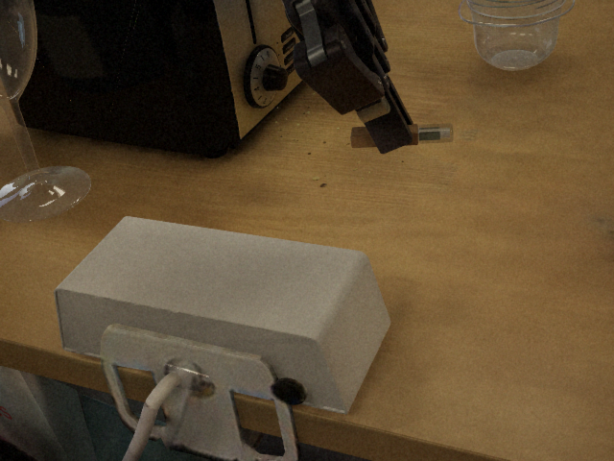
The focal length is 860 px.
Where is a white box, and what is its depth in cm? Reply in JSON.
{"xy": [307, 329], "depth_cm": 44.0}
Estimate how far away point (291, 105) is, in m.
0.765
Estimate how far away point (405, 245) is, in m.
0.581
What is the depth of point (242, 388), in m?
0.476
